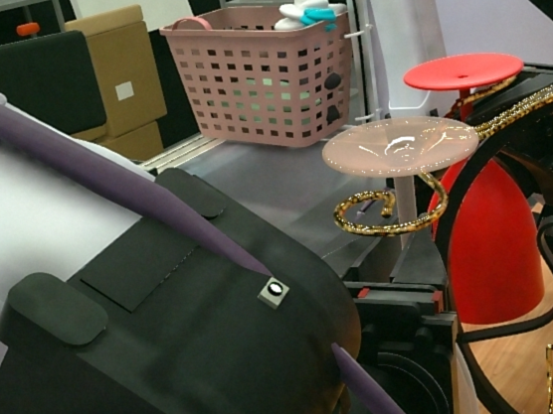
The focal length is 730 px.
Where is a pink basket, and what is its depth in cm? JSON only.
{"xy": [294, 133], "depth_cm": 113.8}
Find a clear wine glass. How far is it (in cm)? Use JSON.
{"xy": [423, 139], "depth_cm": 33.6}
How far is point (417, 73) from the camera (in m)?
0.47
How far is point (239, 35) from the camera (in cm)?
108.4
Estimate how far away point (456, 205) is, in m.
0.41
